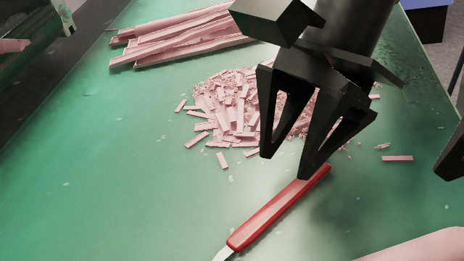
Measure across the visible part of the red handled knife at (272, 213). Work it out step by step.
Actual size: about 1.6 cm
Edge pixels: (264, 205), (277, 219)
Size in the image = sqrt((277 - 264)^2 + (219 - 205)^2) = 19 px
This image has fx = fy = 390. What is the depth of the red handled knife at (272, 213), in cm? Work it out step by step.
Distance = focal length * actual size / size in the image = 390 * 1.6 / 19 = 32.8 cm
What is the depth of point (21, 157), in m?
0.465
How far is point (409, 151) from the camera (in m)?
0.358
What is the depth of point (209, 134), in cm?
43.4
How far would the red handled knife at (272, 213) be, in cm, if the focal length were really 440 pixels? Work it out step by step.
Distance = focal length * actual size / size in the image = 440 * 1.6 / 19 = 37.1 cm
